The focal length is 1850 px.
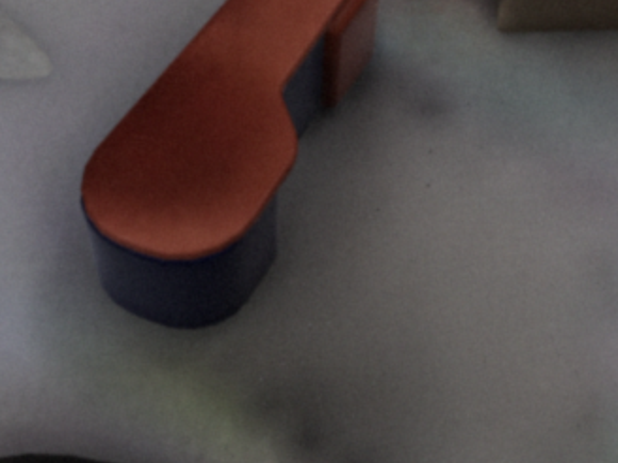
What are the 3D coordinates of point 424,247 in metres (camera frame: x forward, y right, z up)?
(0.673, 0.042, -0.006)

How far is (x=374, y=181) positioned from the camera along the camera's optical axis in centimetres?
68.3

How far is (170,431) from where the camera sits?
2.111ft

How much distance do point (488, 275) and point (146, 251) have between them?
0.448ft

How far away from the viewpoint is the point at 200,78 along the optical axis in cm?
62.4

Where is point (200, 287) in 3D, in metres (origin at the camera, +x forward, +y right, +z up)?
(0.623, -0.036, -0.019)

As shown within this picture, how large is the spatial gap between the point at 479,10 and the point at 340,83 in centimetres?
7.3

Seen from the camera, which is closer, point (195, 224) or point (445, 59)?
point (195, 224)

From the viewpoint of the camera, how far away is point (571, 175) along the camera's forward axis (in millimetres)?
685

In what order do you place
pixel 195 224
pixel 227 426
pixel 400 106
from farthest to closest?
pixel 400 106 > pixel 227 426 > pixel 195 224

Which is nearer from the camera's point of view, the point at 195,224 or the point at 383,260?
the point at 195,224

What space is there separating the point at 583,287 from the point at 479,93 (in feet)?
0.282

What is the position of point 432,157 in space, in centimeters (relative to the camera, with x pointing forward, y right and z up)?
(68.7, 4.6, 2.8)

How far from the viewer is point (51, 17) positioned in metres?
0.708

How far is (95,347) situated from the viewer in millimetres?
655

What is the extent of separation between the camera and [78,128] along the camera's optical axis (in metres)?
0.690

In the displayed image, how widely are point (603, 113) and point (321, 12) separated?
0.416 feet

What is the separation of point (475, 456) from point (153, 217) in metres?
0.141

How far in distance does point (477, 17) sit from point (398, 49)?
3.4cm

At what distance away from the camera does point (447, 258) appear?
0.671 m

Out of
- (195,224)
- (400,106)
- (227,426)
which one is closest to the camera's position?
(195,224)

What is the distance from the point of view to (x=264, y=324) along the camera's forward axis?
2.164 ft

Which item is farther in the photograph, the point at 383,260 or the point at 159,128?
the point at 383,260
